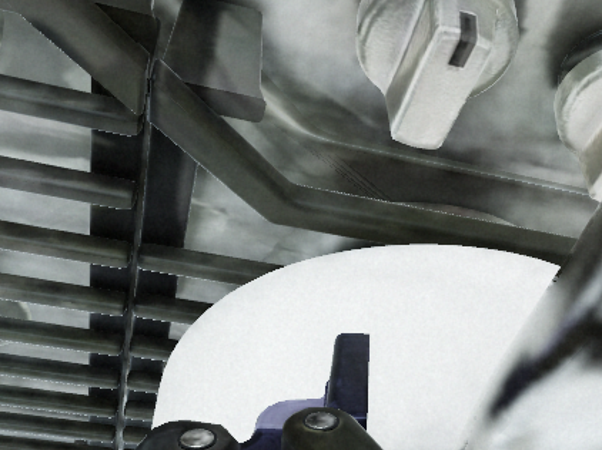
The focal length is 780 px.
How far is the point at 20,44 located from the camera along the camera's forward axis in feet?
0.931

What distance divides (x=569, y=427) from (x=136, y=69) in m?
0.150

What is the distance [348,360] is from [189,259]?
0.142 meters

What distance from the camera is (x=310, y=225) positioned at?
9.95 inches

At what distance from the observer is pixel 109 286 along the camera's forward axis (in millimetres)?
306

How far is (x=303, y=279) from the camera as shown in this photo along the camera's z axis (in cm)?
23.7

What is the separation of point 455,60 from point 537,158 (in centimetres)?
11.0

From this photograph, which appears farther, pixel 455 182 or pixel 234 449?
pixel 455 182

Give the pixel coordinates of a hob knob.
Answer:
(435, 44)

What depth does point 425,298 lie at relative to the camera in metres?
0.219

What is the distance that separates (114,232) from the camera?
0.910ft

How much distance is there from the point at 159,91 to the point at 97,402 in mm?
224

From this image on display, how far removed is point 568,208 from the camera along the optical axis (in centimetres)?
33.5

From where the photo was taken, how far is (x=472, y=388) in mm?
202

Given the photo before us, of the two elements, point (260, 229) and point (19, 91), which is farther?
point (260, 229)

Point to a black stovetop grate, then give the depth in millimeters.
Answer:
(203, 80), 219 millimeters

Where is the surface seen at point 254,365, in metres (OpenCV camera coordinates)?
(-0.013, 0.041, 0.226)

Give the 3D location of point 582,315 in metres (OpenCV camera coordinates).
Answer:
(0.025, 0.008, 0.066)

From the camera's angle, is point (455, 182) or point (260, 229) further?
point (260, 229)
